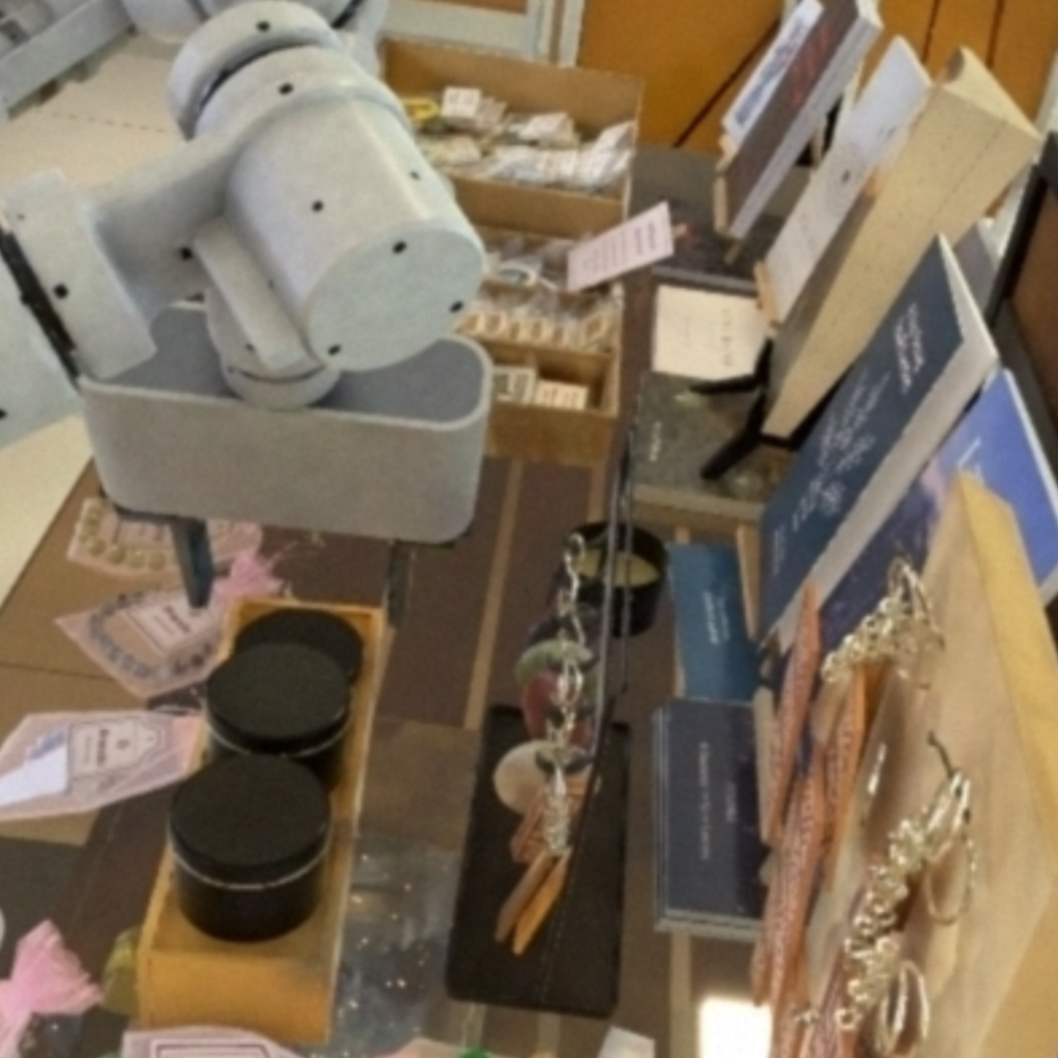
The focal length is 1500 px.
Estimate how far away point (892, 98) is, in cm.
108.0
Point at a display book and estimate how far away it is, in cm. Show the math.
Location: (833, 316)
Edges: (762, 433), (1004, 90)
Span in the image = √((1004 - 762)² + (433 - 90)²) = 420 px
Real span ≈ 24.7 cm
Depth = focal length × real span / span in the image = 1500 × 24.7 / 420 = 88.2 cm
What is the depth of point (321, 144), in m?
0.42
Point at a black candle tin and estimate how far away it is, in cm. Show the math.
Location: (249, 913)
Edges: (175, 900), (322, 895)
Span in the image = √((322 - 175)² + (900 - 895)²) = 147 px
Real span ≈ 6.0 cm
Depth = focal length × real span / span in the image = 1500 × 6.0 / 147 = 61.2 cm
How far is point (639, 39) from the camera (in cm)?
232.1
